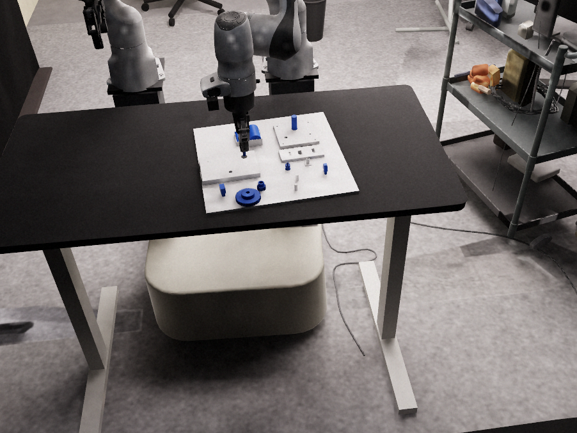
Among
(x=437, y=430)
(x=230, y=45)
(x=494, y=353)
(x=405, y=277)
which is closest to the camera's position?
(x=230, y=45)

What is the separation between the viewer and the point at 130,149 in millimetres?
1748

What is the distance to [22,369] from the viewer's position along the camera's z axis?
7.386ft

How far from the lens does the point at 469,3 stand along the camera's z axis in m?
2.56

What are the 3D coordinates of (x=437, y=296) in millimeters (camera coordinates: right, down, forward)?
(586, 314, 2457)

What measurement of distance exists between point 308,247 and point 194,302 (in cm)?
44.9

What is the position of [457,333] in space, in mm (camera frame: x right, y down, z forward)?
(626, 433, 2316)

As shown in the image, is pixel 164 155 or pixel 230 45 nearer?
pixel 230 45

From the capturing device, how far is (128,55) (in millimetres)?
1913

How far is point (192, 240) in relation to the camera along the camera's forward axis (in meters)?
2.31

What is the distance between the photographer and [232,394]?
2.15 metres

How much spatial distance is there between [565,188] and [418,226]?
0.66 metres

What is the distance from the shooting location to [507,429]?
200.4cm

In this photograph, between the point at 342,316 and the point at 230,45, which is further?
the point at 342,316

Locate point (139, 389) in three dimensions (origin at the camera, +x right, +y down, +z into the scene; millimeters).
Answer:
(-518, 601, 2172)

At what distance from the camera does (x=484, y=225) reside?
2.76 metres

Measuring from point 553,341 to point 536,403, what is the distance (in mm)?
292

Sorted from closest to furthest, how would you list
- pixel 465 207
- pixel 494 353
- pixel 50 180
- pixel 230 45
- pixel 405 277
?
pixel 230 45 → pixel 50 180 → pixel 494 353 → pixel 405 277 → pixel 465 207

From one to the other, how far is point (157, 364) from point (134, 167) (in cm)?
87.5

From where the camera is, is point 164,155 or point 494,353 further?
point 494,353

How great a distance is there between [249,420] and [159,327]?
503mm

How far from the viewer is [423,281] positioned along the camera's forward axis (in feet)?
8.26

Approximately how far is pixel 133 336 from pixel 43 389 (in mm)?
355
